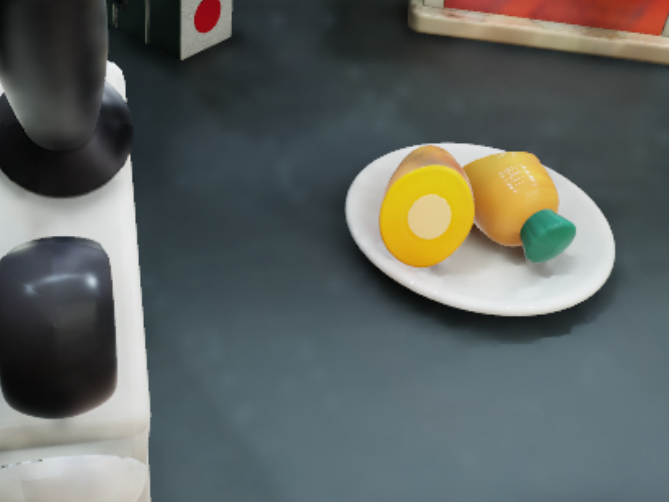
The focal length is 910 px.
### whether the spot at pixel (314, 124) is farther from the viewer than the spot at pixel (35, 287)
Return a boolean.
true

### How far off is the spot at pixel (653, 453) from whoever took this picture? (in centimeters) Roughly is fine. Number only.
28

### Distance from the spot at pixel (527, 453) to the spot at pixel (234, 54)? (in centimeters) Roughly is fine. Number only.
25

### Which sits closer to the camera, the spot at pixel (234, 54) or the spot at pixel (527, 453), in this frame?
spot at pixel (527, 453)

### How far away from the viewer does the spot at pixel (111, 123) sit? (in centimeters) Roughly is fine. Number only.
15

